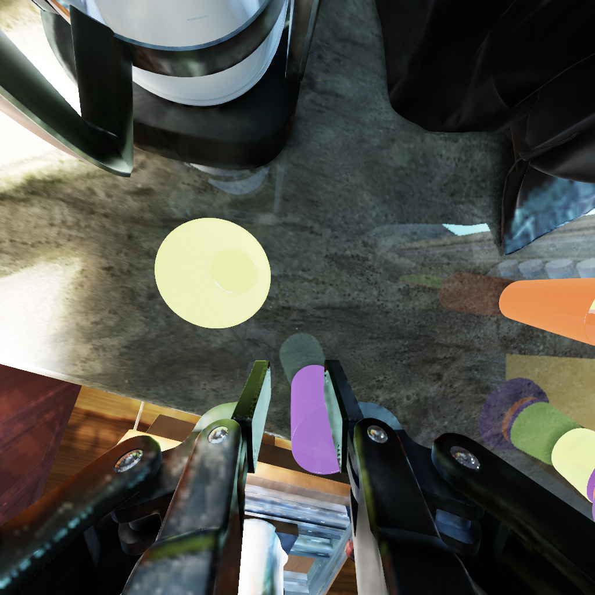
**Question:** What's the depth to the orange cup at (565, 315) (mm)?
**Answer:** 206

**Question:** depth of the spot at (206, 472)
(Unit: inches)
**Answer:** 1.6

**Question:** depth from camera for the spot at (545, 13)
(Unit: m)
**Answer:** 0.171

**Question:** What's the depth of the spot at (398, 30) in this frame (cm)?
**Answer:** 18.4

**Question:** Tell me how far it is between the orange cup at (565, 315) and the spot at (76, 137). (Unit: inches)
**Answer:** 17.5

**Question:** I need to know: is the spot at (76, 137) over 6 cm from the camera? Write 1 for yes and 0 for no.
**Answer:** 1

